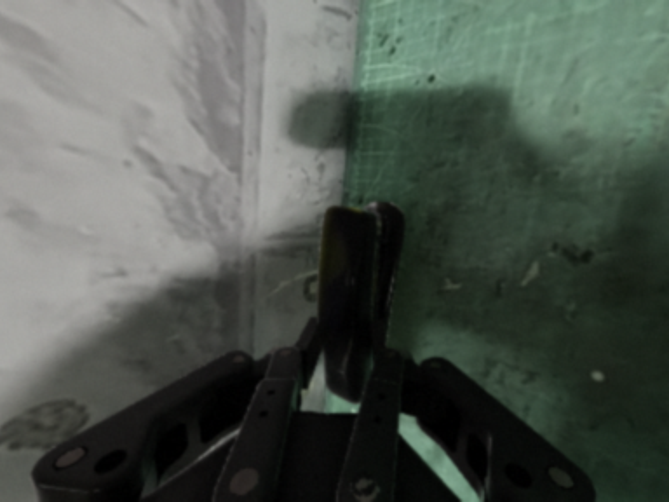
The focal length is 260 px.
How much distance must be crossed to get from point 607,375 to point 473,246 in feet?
0.306

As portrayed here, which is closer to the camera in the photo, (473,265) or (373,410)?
(373,410)

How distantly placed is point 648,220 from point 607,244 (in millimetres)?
18

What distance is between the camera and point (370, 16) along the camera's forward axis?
0.188m

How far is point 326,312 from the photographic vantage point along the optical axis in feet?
0.466

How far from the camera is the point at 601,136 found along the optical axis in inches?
4.35

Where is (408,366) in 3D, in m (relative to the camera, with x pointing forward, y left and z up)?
(0.109, -0.034, -0.050)

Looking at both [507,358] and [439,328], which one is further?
[439,328]

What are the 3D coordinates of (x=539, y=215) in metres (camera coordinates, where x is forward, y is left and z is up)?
(0.129, -0.116, 0.020)

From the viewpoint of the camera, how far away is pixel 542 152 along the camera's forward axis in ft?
0.415

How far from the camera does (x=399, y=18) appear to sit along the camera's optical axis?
0.174 meters

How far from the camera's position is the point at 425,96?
166 millimetres

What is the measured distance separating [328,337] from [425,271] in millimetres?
81

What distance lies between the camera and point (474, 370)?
0.519 feet

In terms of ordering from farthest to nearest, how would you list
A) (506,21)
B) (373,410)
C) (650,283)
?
(506,21) > (650,283) > (373,410)

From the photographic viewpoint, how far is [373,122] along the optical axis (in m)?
0.193

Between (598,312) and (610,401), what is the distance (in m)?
0.046
